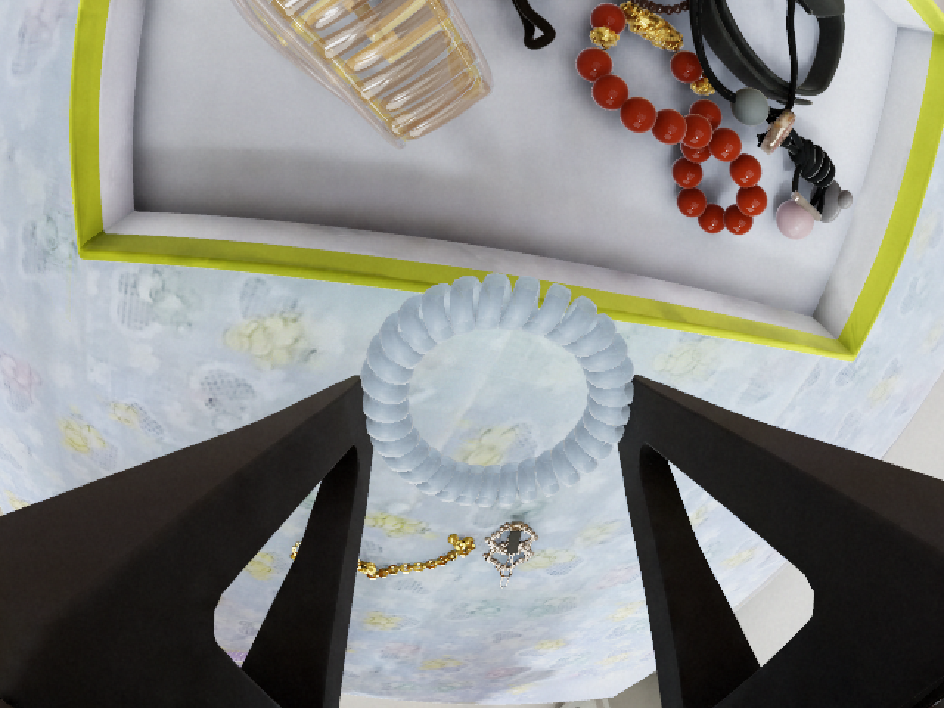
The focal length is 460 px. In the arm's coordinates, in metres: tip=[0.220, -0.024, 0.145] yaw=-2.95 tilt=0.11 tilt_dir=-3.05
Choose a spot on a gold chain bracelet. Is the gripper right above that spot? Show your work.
Gold chain bracelet: at (465, 543)
Spot straight below the gripper: (463, 275)
Error right in the picture ≈ -0.001 m
Error up in the picture ≈ -0.138 m
Picture right, in the arm's axes = (cos(yaw), sin(yaw)) = (cos(-2.95), sin(-2.95)) = (-0.982, -0.190)
Picture up, in the arm's axes = (-sin(yaw), cos(yaw)) = (0.190, -0.982)
Move = error right * picture right + error up * picture up = -0.001 * (-0.982, -0.190) + (-0.138) * (0.190, -0.982) = (-0.025, 0.136) m
New position = tip + move = (0.220, -0.024) + (-0.025, 0.136) = (0.195, 0.112) m
Length of the move = sqrt((-0.025)^2 + 0.136^2) = 0.138 m
Lined up (within 0.02 m)? 0.138 >= 0.02, so no
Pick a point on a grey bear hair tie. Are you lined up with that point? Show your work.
Grey bear hair tie: at (826, 195)
Spot straight below the gripper: (463, 275)
Error right in the picture ≈ 0.135 m
Error up in the picture ≈ 0.039 m
Picture right, in the arm's axes = (cos(yaw), sin(yaw)) = (cos(-2.95), sin(-2.95)) = (-0.982, -0.190)
Picture up, in the arm's axes = (-sin(yaw), cos(yaw)) = (0.190, -0.982)
Move = error right * picture right + error up * picture up = 0.135 * (-0.982, -0.190) + 0.039 * (0.190, -0.982) = (-0.125, -0.064) m
New position = tip + move = (0.220, -0.024) + (-0.125, -0.064) = (0.095, -0.088) m
Length of the move = sqrt((-0.125)^2 + (-0.064)^2) = 0.140 m
Lined up (within 0.02 m)? 0.140 >= 0.02, so no
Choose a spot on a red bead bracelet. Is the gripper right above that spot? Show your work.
Red bead bracelet: at (593, 64)
Spot straight below the gripper: (463, 275)
Error right in the picture ≈ 0.034 m
Error up in the picture ≈ 0.068 m
Picture right, in the arm's axes = (cos(yaw), sin(yaw)) = (cos(-2.95), sin(-2.95)) = (-0.982, -0.190)
Picture up, in the arm's axes = (-sin(yaw), cos(yaw)) = (0.190, -0.982)
Move = error right * picture right + error up * picture up = 0.034 * (-0.982, -0.190) + 0.068 * (0.190, -0.982) = (-0.020, -0.073) m
New position = tip + move = (0.220, -0.024) + (-0.020, -0.073) = (0.200, -0.097) m
Length of the move = sqrt((-0.020)^2 + (-0.073)^2) = 0.076 m
Lined up (within 0.02 m)? 0.076 >= 0.02, so no
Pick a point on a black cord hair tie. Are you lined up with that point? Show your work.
Black cord hair tie: at (758, 109)
Spot straight below the gripper: (463, 275)
Error right in the picture ≈ 0.085 m
Error up in the picture ≈ 0.063 m
Picture right, in the arm's axes = (cos(yaw), sin(yaw)) = (cos(-2.95), sin(-2.95)) = (-0.982, -0.190)
Picture up, in the arm's axes = (-sin(yaw), cos(yaw)) = (0.190, -0.982)
Move = error right * picture right + error up * picture up = 0.085 * (-0.982, -0.190) + 0.063 * (0.190, -0.982) = (-0.072, -0.078) m
New position = tip + move = (0.220, -0.024) + (-0.072, -0.078) = (0.148, -0.102) m
Length of the move = sqrt((-0.072)^2 + (-0.078)^2) = 0.106 m
Lined up (within 0.02 m)? 0.106 >= 0.02, so no
